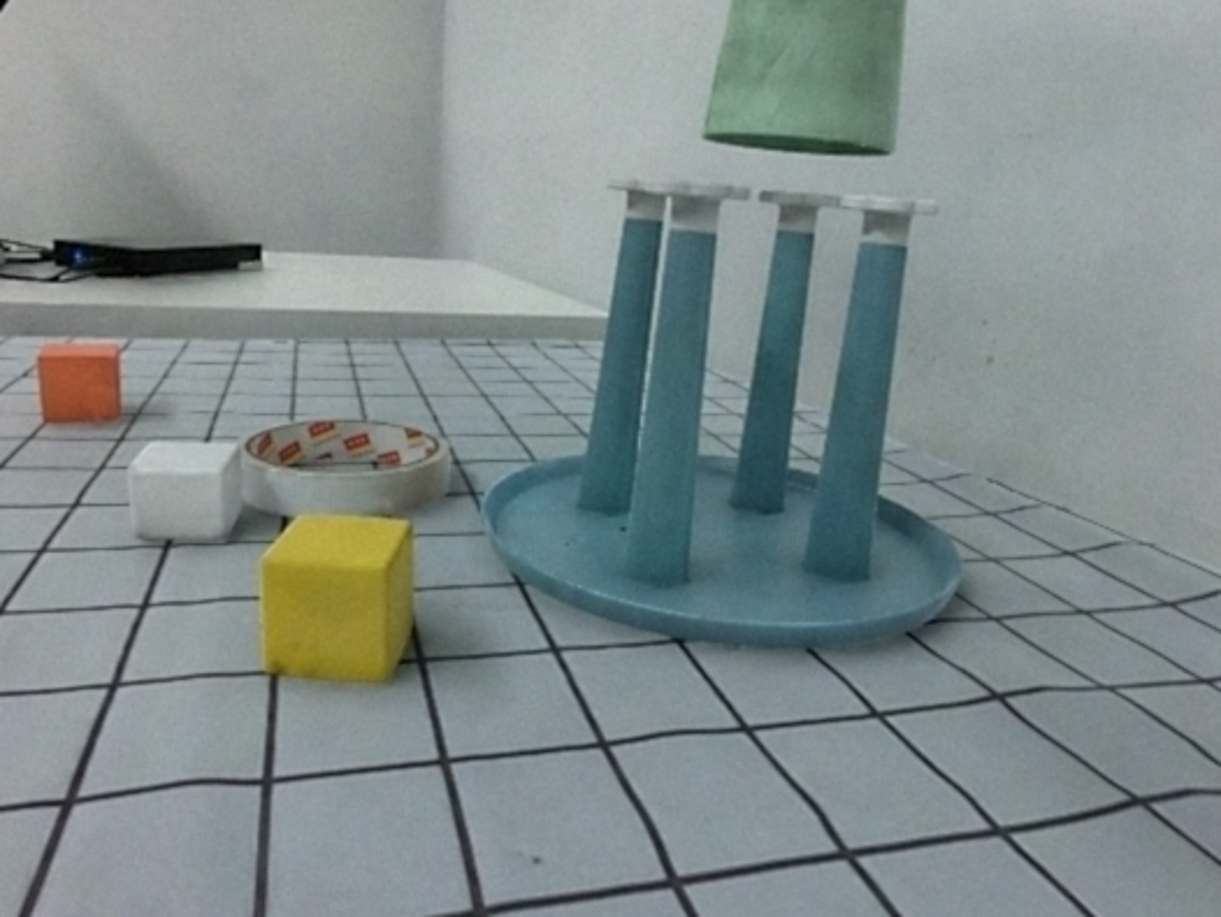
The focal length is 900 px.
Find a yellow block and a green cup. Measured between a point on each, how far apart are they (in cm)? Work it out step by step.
Yellow block: at (309, 572), depth ≈ 23.1 cm
Green cup: at (802, 84), depth ≈ 31.4 cm
Offset in the image plane ≈ 21.7 cm
Depth offset = 31.4 - 23.1 = 8.3 cm
Total distance = sqrt(offset in the image plane^2 + depth offset^2) = sqrt(21.7^2 + 8.3^2) = 23.2 cm
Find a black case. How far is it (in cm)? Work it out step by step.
Location: (121, 251)
Edges: (53, 259), (262, 253)
Size in the image = sqrt((262 - 53)^2 + (259 - 253)^2) = 209 px
Physical size ≈ 21.6 cm
Distance from the camera = focal length * physical size / size in the image = 900 * 21.6 / 209 = 93.0 cm
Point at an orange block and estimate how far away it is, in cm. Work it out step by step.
Location: (80, 377)
Edges: (78, 343), (78, 421)
Size in the image = 421 - 343 = 78 px
Physical size ≈ 4.1 cm
Distance from the camera = focal length * physical size / size in the image = 900 * 4.1 / 78 = 47.3 cm
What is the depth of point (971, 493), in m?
0.444
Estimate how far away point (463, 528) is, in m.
0.353
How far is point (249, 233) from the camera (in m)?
1.530
